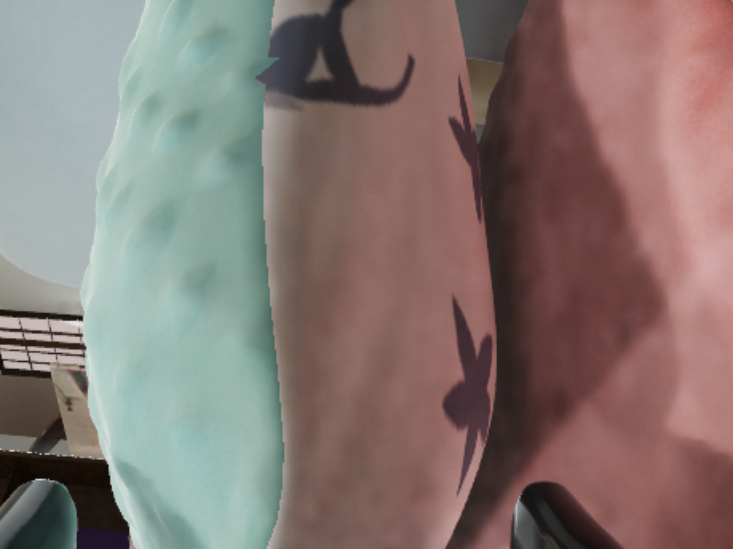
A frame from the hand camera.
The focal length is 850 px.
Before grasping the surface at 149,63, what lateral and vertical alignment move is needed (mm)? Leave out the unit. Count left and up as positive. +29, +54
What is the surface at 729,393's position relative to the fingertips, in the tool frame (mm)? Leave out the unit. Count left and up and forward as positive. -75, +19, +5
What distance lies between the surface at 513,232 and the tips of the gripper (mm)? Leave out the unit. 113
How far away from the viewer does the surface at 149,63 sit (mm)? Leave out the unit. 188
